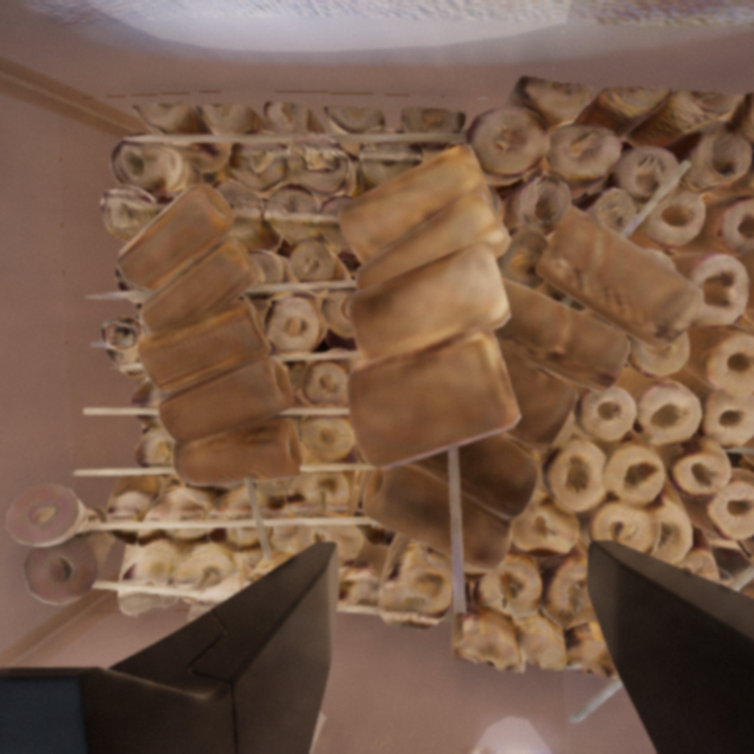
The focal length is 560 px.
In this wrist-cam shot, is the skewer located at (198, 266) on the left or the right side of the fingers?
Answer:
left
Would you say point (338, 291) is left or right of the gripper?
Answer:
left
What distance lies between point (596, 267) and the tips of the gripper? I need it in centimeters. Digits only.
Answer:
8.2
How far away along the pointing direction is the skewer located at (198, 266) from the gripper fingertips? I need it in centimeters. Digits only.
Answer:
7.9
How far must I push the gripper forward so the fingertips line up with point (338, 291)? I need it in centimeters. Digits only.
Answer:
9.7
